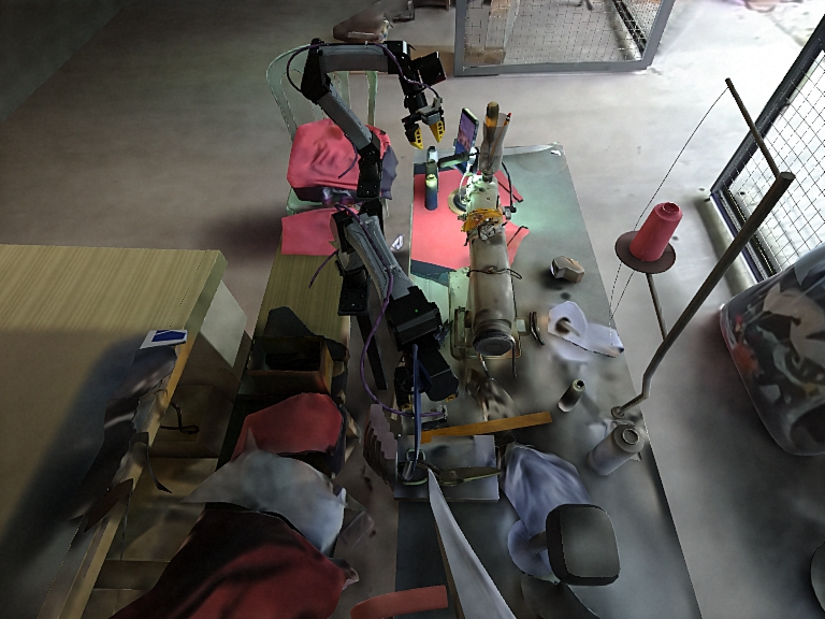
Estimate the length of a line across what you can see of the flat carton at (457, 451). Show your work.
Physical span ≈ 15.2 cm
Endpoints: (423, 451), (495, 451)
Span in the image = 495 − 423 = 72 px
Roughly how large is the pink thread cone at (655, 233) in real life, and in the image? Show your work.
Physical span ≈ 11.6 cm
Endpoints: (639, 259), (675, 203)
Span in the image = √((675 − 639)² + (259 − 203)²) = 67 px
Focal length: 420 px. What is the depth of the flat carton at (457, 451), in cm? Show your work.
Depth = focal length × physical span / span in the image = 420 × 15.2 / 72 = 88.7 cm
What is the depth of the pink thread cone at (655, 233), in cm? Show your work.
Depth = focal length × physical span / span in the image = 420 × 11.6 / 67 = 72.7 cm
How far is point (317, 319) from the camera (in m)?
1.55
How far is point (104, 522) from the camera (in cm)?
83.1
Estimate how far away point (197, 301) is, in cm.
111.7
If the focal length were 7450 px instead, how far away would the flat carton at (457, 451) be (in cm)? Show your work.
Depth = focal length × physical span / span in the image = 7450 × 15.2 / 72 = 1572.8 cm
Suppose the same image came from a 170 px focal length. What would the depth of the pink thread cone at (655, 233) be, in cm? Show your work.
Depth = focal length × physical span / span in the image = 170 × 11.6 / 67 = 29.4 cm
